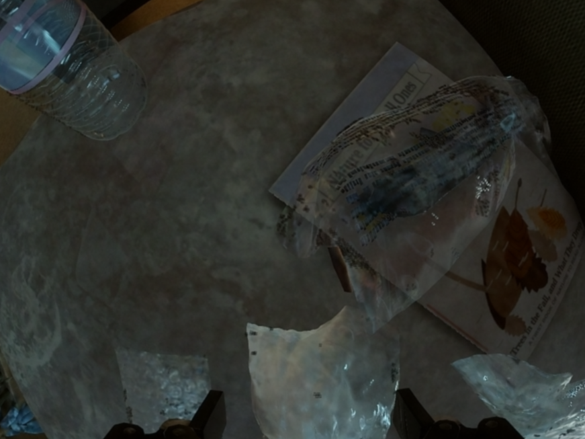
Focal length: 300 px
Query: How far back from the lens is the crumpled clear plastic packaging at x=340, y=238, in inches? No need to be exact.
Result: 5
Query: In this picture, how far from the camera is the point at x=303, y=33, in inches? No need to be exact.
Result: 8
Query: The plastic wrap at x=338, y=374 or the point at x=532, y=60, which one's closer?
Result: plastic wrap at x=338, y=374
Query: Length of the straight line joining the plastic wrap at x=338, y=374 and the point at x=303, y=289, in inches? No need to be exact.
Result: 3
Query: Find the distance between the point at x=303, y=289 and the camera. Report lengths in inches. No need to be exact.
Result: 7
Query: Tell me how far into the scene the point at x=196, y=74 sits, measured from the camera. Report lengths in inches. No need to be exact.
Result: 8
